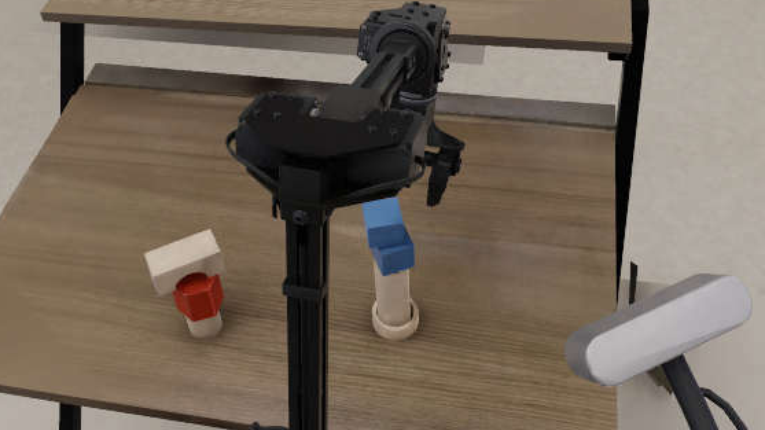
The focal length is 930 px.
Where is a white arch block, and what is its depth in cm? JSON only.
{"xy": [191, 257], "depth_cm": 81.9}
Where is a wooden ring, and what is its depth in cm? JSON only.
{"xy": [411, 329], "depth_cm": 85.4}
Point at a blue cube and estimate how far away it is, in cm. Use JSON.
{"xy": [389, 265], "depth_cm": 79.4}
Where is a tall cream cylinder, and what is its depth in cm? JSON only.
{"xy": [386, 294], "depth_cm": 82.5}
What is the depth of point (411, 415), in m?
0.801
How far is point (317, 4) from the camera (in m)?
1.023
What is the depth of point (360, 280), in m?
0.911
